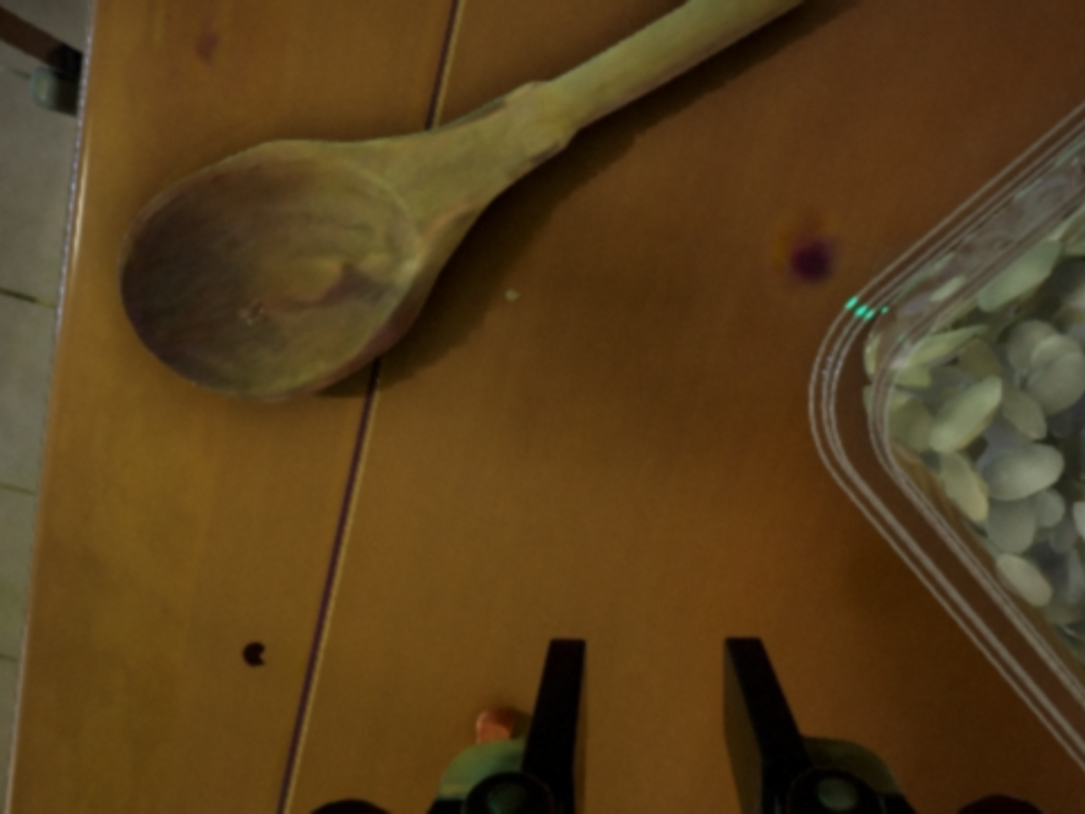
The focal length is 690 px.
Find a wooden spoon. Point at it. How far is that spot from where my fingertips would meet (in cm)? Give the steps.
Where the fingertips would meet: at (654, 678), depth ≈ 13.4 cm
Wooden spoon: at (261, 261), depth ≈ 17.0 cm
Forward = object depth − fingertip depth = 17.0 − 13.4 = 3.6 cm
Right of the fingertips ≈ -9.6 cm
Down from the fingertips ≈ -8.9 cm
Straight-line distance = √(forward² + right² + down²) = √(3.6² + (-9.6)² + (-8.9)²) = 13.6 cm
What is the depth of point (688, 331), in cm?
18.6
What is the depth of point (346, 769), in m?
0.216
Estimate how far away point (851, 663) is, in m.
0.211
